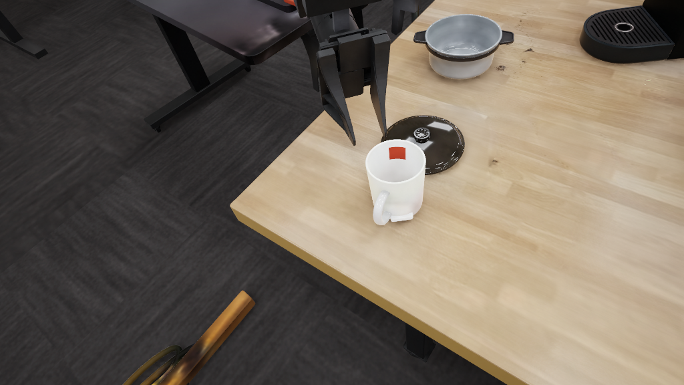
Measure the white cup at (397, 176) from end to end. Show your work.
True size ≈ 10.4 cm
Endpoints: (392, 139), (404, 220)
Apparent size = √((404 − 392)² + (220 − 139)²) = 82 px
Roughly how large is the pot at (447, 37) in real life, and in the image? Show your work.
True size ≈ 12.8 cm
Endpoints: (430, 65), (494, 21)
Apparent size = √((494 − 430)² + (65 − 21)²) = 78 px
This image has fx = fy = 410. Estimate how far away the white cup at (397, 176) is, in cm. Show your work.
Distance from the camera = focal length × true size / apparent size = 410 × 10.4 / 82 = 52.0 cm
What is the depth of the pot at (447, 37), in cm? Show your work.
Distance from the camera = focal length × true size / apparent size = 410 × 12.8 / 78 = 67.3 cm
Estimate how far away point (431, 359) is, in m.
1.092
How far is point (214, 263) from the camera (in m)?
1.381
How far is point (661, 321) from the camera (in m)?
0.414
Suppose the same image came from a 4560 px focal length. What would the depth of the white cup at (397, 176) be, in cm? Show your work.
Distance from the camera = focal length × true size / apparent size = 4560 × 10.4 / 82 = 578.3 cm
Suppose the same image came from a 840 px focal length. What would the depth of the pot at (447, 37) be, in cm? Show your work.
Distance from the camera = focal length × true size / apparent size = 840 × 12.8 / 78 = 137.8 cm
